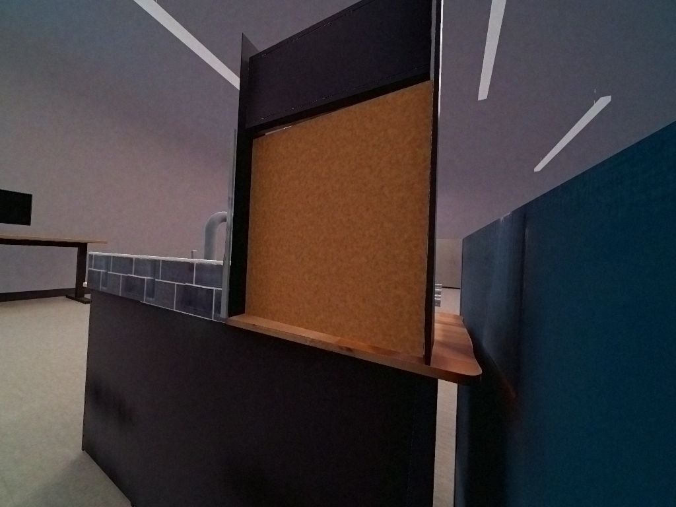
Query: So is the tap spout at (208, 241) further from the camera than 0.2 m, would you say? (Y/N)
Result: Y
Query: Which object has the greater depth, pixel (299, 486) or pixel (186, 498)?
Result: pixel (186, 498)
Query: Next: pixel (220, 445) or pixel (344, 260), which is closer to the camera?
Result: pixel (344, 260)
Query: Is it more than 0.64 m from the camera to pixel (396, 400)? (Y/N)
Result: N
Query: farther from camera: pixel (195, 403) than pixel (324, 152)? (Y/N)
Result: Y
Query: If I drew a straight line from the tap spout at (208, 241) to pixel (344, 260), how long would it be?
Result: 0.391 m
